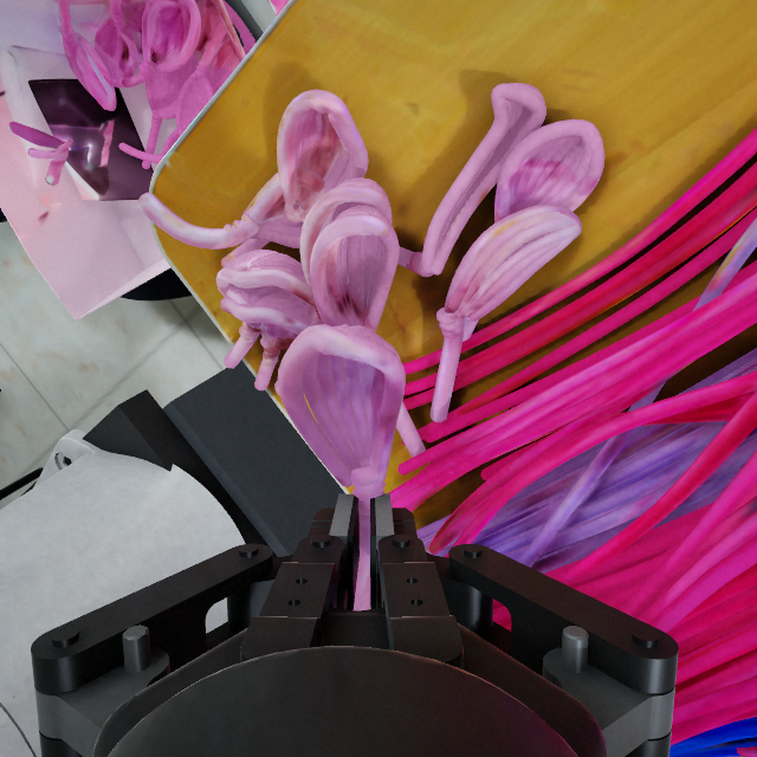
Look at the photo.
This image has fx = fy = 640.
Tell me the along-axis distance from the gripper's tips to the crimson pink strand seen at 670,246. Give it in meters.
0.048
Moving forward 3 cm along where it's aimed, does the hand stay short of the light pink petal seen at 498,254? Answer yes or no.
yes
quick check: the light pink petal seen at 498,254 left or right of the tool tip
right
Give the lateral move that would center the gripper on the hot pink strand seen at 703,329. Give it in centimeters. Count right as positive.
11.2
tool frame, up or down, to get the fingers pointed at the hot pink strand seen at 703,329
up
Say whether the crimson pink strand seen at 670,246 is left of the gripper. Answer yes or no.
no
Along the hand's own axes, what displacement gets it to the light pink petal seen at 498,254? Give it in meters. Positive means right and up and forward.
0.051, 0.089, 0.056
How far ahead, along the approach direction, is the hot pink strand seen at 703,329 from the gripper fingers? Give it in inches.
0.7
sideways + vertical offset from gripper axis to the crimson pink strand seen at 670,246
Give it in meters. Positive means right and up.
0.113, 0.091
